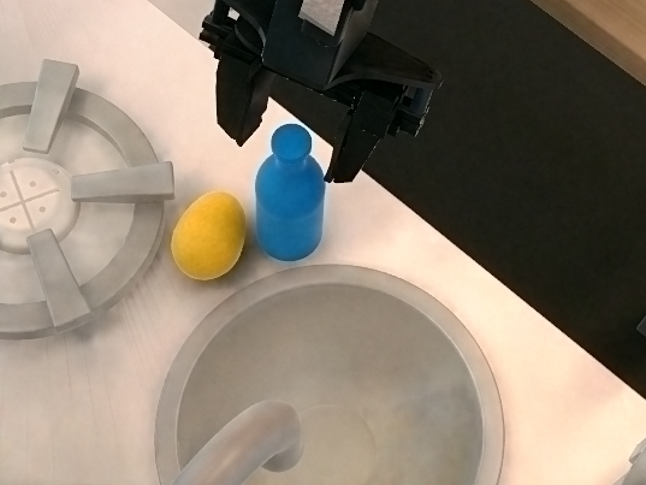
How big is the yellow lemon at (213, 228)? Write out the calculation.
Actual size ≈ 4.3 cm
Opposite edges: (190, 276), (230, 195)
Size in pixels = √((230 − 190)² + (276 − 195)²) = 90 px
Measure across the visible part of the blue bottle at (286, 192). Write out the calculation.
Actual size ≈ 3.1 cm
Opposite edges: (255, 192), (324, 192)
Size in pixels = 324 − 255 = 69 px
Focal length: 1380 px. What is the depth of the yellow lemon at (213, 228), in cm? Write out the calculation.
Distance from the camera = focal length × actual size ÷ size in pixels = 1380 × 4.3 ÷ 90 = 65.9 cm
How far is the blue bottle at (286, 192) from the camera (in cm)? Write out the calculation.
Distance from the camera = focal length × actual size ÷ size in pixels = 1380 × 3.1 ÷ 69 = 62.0 cm
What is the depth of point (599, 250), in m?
1.219
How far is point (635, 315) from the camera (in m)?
1.197
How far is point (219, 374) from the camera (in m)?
0.664
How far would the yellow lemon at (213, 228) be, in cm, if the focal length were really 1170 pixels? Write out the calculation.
Distance from the camera = focal length × actual size ÷ size in pixels = 1170 × 4.3 ÷ 90 = 55.9 cm
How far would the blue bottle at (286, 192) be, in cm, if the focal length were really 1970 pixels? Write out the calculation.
Distance from the camera = focal length × actual size ÷ size in pixels = 1970 × 3.1 ÷ 69 = 88.5 cm
